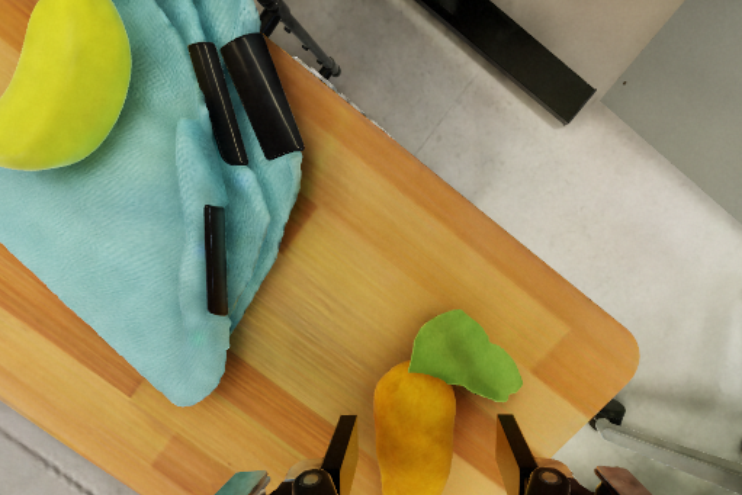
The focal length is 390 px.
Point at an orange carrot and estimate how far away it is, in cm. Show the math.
Pixel: (462, 354)
Opposite edges: (381, 482), (485, 332)
Span in pixels = sqrt((485 - 381)^2 + (482 - 332)^2) = 183 px
Real span ≈ 8.6 cm
Distance = focal length * real span / span in pixels = 390 * 8.6 / 183 = 18.3 cm
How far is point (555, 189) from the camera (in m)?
0.727
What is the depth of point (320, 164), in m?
0.180
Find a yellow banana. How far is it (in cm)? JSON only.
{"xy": [66, 93], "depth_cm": 14.2}
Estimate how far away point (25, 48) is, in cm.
13.8
